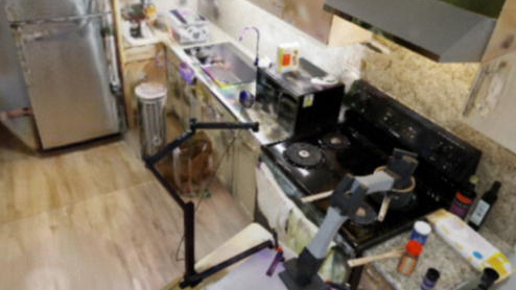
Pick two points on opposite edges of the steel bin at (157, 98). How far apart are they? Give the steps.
Physical size ≈ 22.9 cm
Opposite edges: (137, 123), (166, 123)
Size in the image = 166 - 137 = 29 px
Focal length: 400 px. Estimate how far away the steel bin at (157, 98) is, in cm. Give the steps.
Depth = focal length · physical size / size in the image = 400 · 22.9 / 29 = 315.9 cm
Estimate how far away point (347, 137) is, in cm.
230.6
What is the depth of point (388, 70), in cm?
213.6
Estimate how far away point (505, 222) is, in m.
1.744
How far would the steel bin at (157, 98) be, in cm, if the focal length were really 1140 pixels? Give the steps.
Depth = focal length · physical size / size in the image = 1140 · 22.9 / 29 = 900.2 cm
